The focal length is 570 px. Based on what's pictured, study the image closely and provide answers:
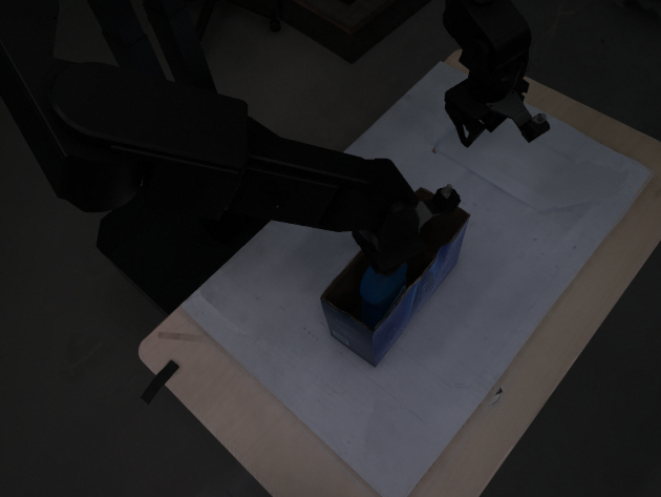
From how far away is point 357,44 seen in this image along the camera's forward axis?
89.01 inches

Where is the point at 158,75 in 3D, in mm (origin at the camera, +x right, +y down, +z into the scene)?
(-320, -323, 1061)

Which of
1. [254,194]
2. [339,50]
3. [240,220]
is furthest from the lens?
[339,50]

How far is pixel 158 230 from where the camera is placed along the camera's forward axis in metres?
1.600

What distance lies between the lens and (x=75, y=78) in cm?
46.6

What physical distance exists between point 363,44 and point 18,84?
1.949 m

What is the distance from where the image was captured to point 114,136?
45.9 cm

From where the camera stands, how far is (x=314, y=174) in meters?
0.567

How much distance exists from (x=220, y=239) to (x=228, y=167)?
105.4 centimetres

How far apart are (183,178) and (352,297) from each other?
492 mm

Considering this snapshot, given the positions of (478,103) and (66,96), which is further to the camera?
(478,103)

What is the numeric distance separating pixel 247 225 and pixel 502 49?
3.316 ft

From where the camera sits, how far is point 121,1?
36.23 inches

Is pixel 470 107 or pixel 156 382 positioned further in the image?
pixel 156 382

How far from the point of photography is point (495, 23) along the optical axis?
69.2cm

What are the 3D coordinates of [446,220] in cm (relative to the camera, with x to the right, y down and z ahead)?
(18.9, -4.6, 92.8)

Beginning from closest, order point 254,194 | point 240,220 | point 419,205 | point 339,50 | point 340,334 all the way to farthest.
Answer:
point 254,194, point 419,205, point 340,334, point 240,220, point 339,50

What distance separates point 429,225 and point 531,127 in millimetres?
280

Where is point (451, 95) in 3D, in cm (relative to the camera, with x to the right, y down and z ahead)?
(16.8, -21.3, 79.0)

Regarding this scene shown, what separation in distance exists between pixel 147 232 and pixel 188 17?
0.724 meters

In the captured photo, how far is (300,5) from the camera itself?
2.405 meters

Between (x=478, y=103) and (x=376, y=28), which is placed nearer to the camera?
(x=478, y=103)

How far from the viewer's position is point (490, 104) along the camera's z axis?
30.38 inches
